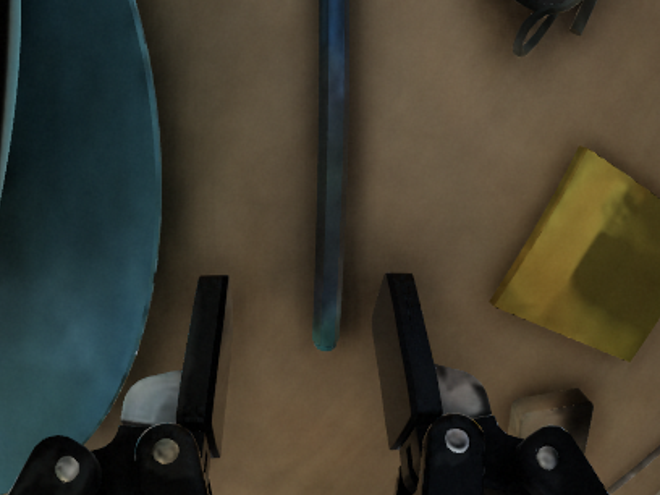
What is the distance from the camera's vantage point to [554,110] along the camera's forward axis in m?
0.131

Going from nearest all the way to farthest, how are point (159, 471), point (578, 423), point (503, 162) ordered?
point (159, 471) < point (503, 162) < point (578, 423)

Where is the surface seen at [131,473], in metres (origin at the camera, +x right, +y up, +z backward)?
(-0.035, -0.043, -0.081)

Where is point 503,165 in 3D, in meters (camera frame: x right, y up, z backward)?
(0.050, 0.022, -0.135)

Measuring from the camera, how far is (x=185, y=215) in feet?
0.429

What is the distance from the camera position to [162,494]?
0.075m

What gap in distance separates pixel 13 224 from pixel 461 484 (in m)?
0.128

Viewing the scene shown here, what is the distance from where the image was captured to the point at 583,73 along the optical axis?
128 mm

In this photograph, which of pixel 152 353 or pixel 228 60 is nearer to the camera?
pixel 228 60

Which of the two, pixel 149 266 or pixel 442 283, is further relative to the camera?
pixel 442 283

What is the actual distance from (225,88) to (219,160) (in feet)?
0.063

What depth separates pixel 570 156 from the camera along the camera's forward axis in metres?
0.136

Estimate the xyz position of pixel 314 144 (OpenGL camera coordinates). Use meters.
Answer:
(-0.004, 0.027, -0.128)

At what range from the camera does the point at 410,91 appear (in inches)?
4.95

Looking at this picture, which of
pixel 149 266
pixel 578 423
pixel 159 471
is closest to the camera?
pixel 159 471

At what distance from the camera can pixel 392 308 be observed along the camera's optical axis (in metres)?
0.111

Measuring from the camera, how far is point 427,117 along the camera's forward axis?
0.128m

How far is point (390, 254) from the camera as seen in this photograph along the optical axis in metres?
0.140

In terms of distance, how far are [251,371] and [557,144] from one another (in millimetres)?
113

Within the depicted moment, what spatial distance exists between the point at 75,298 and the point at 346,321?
7.7cm

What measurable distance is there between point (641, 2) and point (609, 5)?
14mm

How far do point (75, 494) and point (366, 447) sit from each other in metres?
0.109

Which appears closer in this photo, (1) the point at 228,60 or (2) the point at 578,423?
(1) the point at 228,60
